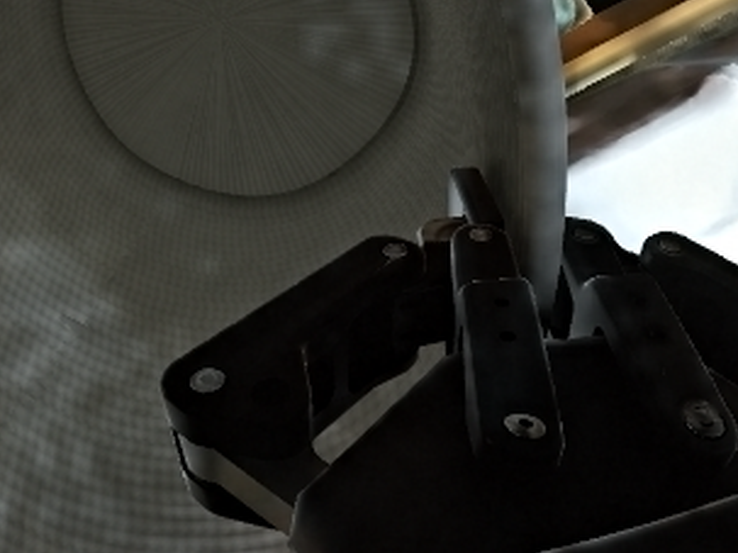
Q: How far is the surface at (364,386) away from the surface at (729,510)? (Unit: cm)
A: roughly 8.6 cm
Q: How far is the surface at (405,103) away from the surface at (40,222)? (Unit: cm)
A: roughly 29.0 cm
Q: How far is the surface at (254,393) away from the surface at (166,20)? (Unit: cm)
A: roughly 44.3 cm
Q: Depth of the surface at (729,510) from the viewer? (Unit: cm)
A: roughly 4.0 cm
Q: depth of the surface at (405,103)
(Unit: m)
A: roughly 0.454 m
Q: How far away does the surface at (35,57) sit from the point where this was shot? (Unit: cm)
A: roughly 44.5 cm
